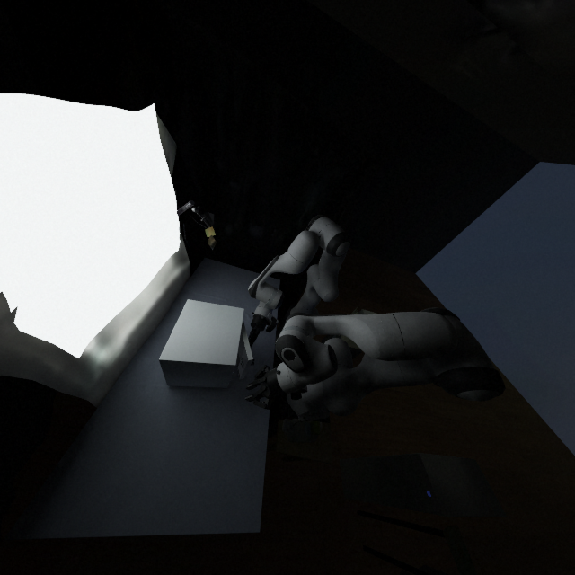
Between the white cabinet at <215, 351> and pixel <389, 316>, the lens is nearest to pixel <389, 316>.
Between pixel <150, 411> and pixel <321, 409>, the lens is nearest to pixel <150, 411>.
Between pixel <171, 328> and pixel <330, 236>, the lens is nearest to pixel <330, 236>.
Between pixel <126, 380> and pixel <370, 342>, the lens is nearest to pixel <370, 342>.
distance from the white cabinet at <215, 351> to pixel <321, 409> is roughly 528 millimetres
